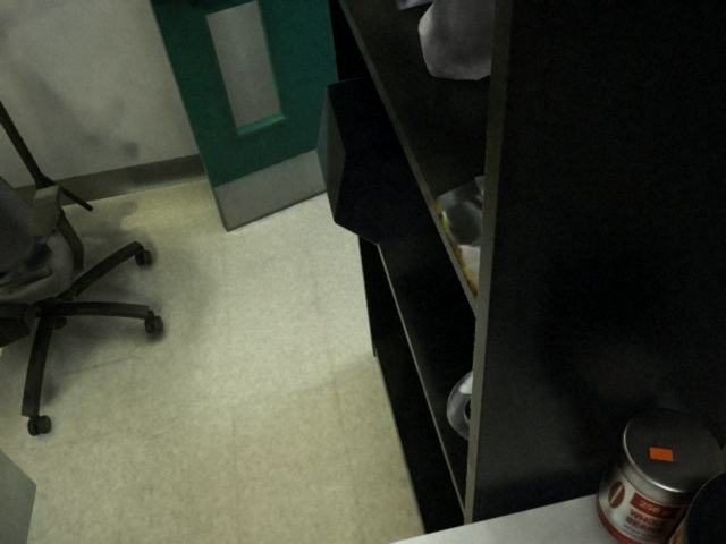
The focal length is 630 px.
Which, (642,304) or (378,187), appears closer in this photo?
(642,304)

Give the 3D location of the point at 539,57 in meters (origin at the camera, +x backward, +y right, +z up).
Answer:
(-0.344, 0.096, 0.116)

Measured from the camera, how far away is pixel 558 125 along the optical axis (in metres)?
0.378

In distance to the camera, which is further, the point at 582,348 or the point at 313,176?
the point at 313,176

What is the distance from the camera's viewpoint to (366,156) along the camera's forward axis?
3.540 ft

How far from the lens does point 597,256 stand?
0.469 metres

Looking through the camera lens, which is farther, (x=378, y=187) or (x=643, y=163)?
(x=378, y=187)

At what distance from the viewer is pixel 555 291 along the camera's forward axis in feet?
1.603

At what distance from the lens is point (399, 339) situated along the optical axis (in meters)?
1.891

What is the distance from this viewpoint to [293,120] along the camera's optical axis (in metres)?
2.228

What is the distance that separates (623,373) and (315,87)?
1.802m

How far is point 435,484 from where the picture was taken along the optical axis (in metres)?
1.567

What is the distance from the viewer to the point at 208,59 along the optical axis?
1.946 m

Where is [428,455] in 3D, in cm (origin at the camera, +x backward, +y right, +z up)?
(-162.3, 16.7, -46.9)

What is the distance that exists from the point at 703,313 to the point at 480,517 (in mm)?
370

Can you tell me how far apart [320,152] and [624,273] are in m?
0.888

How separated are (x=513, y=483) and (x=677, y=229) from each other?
37.3 centimetres
